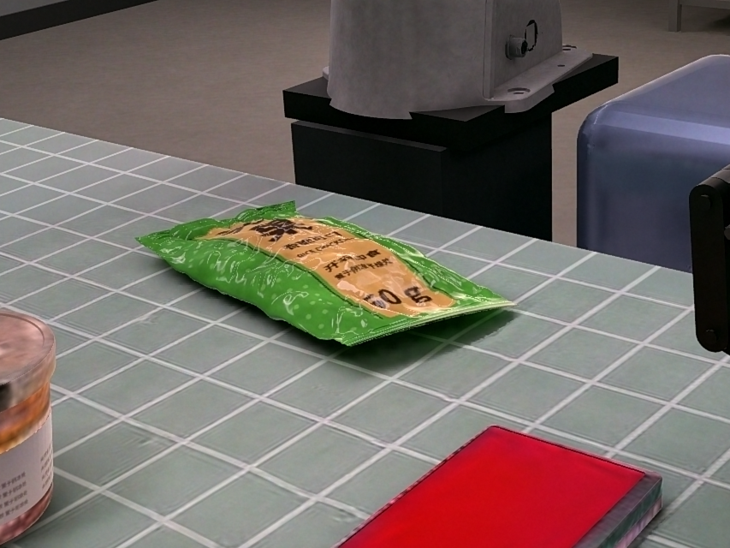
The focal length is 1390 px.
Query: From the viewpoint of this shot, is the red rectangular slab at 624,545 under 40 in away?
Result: Yes.
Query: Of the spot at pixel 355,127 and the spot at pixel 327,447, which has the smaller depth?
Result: The spot at pixel 327,447 is closer to the camera.
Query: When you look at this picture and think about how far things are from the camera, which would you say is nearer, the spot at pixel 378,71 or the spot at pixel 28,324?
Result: The spot at pixel 28,324 sits closer.
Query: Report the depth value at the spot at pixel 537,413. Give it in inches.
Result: 23.5 in.
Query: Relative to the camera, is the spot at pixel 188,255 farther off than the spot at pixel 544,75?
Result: No.
